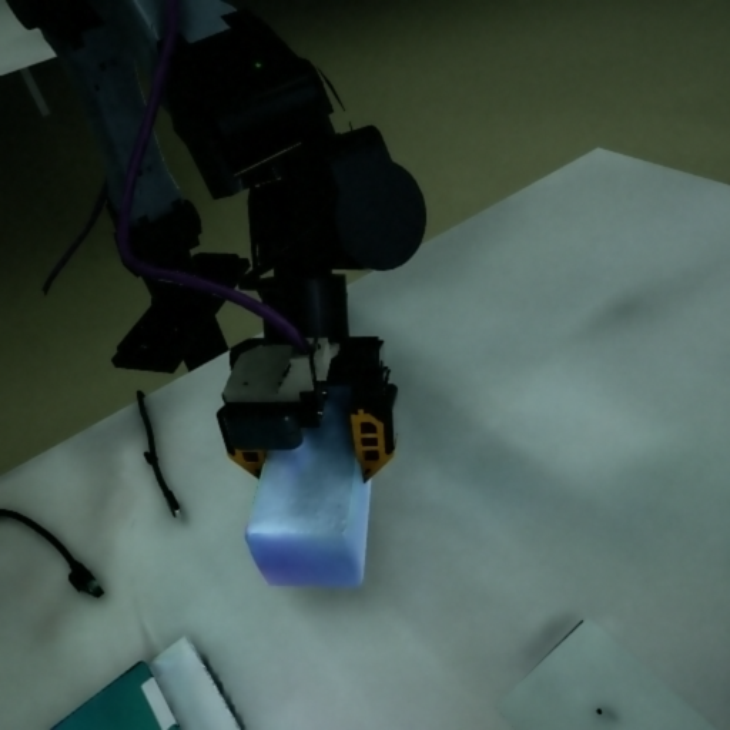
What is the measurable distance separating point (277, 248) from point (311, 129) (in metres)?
0.077

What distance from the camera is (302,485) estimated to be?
16.44 inches

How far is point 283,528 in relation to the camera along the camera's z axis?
394 millimetres

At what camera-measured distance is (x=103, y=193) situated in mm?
671

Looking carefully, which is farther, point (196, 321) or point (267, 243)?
point (196, 321)

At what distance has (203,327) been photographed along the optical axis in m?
0.772

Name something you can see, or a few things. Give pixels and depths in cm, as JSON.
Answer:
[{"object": "black cable", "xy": [64, 551], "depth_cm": 54.8}]

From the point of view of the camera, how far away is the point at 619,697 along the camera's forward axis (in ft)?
1.308

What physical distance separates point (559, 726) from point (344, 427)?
229mm

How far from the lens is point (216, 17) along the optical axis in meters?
0.381

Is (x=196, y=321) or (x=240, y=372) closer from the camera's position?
(x=240, y=372)

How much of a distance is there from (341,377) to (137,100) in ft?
1.172

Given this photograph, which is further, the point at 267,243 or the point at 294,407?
the point at 267,243

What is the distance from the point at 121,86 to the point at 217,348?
0.357 meters

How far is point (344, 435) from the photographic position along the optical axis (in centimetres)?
44.7

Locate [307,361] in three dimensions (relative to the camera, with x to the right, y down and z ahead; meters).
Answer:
(-0.030, -0.002, 0.333)

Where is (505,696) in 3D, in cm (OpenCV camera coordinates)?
(8.9, 21.1, 41.0)

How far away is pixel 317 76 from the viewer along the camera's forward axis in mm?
394
